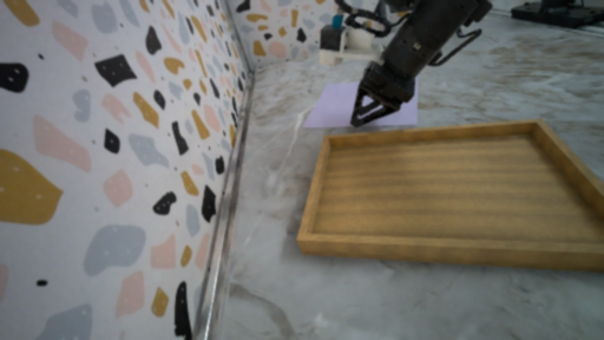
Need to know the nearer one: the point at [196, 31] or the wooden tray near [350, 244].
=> the wooden tray near [350, 244]
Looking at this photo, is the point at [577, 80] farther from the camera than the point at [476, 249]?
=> yes
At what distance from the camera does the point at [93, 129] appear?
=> 20.5 cm
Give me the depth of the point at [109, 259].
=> 18.8 cm
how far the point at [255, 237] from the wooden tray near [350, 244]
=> 11.7 cm
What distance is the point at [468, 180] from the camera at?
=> 29.1 cm
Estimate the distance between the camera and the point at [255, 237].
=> 30.5 cm
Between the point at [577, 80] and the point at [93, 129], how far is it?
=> 63.3 cm
